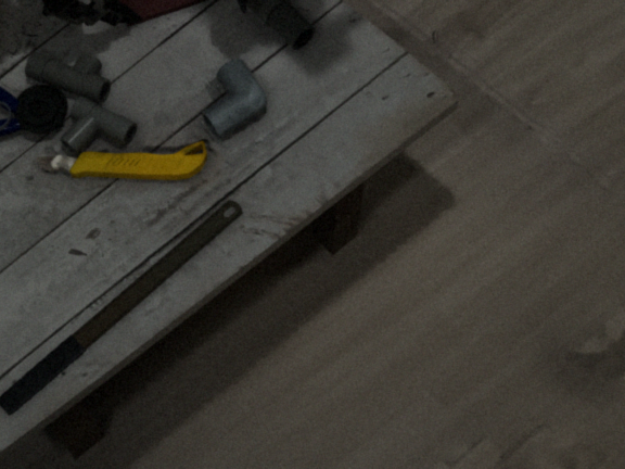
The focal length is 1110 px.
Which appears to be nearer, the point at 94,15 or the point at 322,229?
the point at 94,15

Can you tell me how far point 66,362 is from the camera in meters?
0.926

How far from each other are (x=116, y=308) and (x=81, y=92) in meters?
0.207

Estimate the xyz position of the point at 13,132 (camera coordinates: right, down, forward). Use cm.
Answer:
(-26.9, -9.1, 100.8)

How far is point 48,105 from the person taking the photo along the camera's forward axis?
100.9 centimetres

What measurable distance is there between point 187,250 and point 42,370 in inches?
6.20

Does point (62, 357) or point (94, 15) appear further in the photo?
point (94, 15)

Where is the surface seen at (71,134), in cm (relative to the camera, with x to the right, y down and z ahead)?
(-21.4, -8.9, 99.3)

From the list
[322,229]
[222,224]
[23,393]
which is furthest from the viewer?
[322,229]

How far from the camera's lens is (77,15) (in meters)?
0.990

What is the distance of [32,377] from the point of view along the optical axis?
3.021ft

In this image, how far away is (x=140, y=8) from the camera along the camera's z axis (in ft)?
3.491

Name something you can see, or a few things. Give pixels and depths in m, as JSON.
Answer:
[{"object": "saw blade", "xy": [47, 372], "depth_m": 0.922}, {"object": "gray pvc tee fitting", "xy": [94, 90], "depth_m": 1.009}, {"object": "gray pipe elbow", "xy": [225, 114], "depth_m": 0.997}]

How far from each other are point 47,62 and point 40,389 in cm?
30.2

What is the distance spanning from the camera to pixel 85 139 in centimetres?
99.7

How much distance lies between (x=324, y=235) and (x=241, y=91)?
234mm

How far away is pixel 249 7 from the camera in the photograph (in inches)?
41.54

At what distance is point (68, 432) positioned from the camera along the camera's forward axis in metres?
1.042
